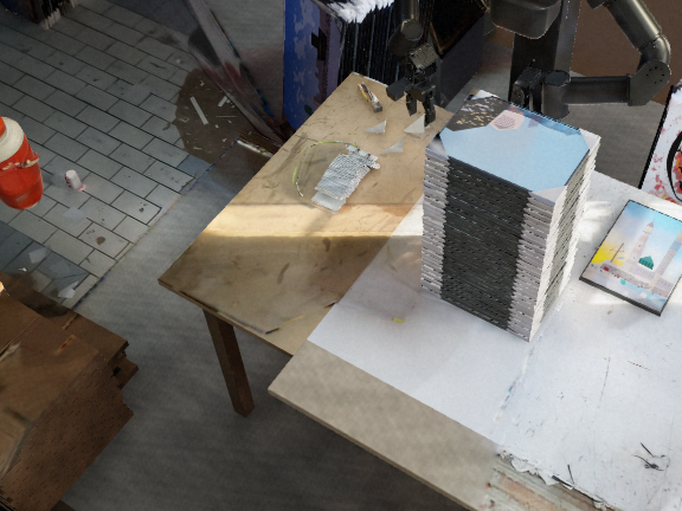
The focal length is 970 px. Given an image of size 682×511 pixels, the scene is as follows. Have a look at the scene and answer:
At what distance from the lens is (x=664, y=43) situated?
8.381ft

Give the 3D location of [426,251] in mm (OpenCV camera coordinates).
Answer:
(235, -11, 2655)

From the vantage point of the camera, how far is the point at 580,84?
2.615 metres

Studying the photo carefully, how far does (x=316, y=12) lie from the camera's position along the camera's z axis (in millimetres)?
3651

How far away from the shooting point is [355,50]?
12.272 feet

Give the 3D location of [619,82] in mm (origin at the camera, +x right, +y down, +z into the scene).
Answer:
(748, -465, 2597)

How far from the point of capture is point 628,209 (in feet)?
9.568

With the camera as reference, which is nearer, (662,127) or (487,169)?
(487,169)

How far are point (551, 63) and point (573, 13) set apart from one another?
166 mm

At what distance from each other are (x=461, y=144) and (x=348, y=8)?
4.646 feet

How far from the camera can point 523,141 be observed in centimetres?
235.8

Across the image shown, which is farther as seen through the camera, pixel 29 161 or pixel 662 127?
pixel 662 127

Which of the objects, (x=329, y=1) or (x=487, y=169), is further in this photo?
(x=329, y=1)

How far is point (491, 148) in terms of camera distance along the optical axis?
235.1 centimetres

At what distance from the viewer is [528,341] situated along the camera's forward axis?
266.5cm

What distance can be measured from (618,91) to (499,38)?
2093mm

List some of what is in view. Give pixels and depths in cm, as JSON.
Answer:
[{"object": "red water jug", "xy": [12, 183], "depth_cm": 275.6}]

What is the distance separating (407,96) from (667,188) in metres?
1.046
